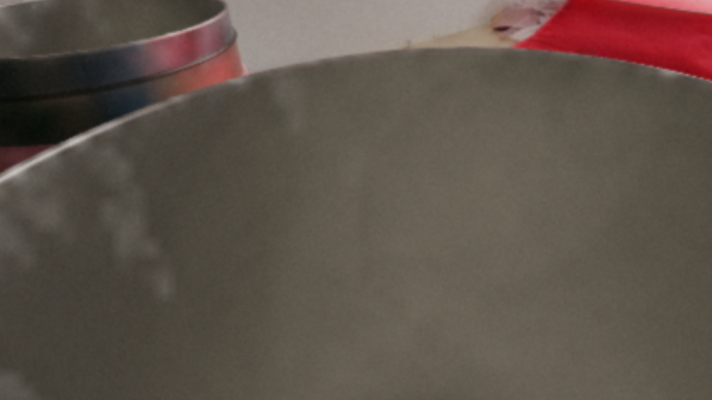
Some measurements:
Please tell me the depth of the surface at (x=321, y=388) as seen from the camera. Give it in cm. Return JSON. Answer: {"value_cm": 9.8}
Please tell me the depth of the surface at (x=505, y=321) as seen from the camera. Give it in cm. Return JSON. Answer: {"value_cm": 8.7}
So how far away from us is the surface at (x=373, y=257) in this picture? Give it in cm. Return JSON. Answer: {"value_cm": 8.3}
Nearer to camera: the surface at (x=624, y=238), or the surface at (x=183, y=54)? Return JSON. Answer: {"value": "surface at (x=624, y=238)"}
Distance of the surface at (x=540, y=140) from the lens? Give it in cm. Return JSON. Answer: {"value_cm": 5.9}
The surface at (x=624, y=238) and the surface at (x=183, y=54): distance? Give it in cm. Return JSON. Answer: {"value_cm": 10.8}
Estimate how far from the lens the surface at (x=687, y=393) is. Give it in cm. Return JSON. Answer: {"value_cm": 5.6}
